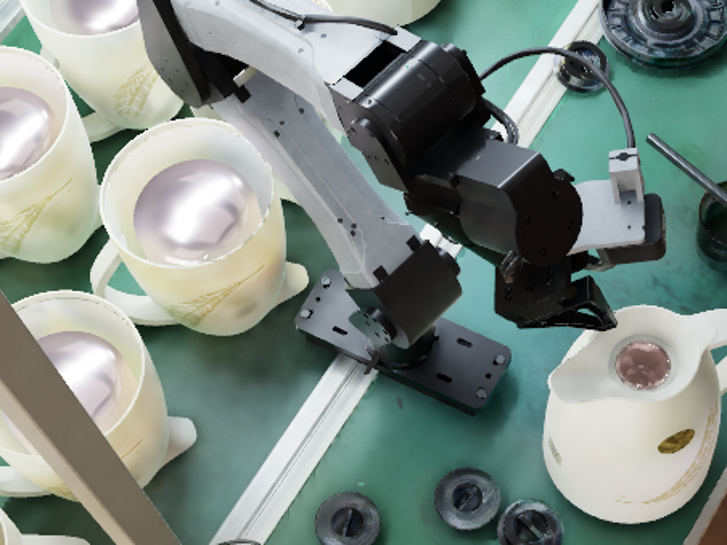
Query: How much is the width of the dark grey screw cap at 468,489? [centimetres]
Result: 5.8 centimetres
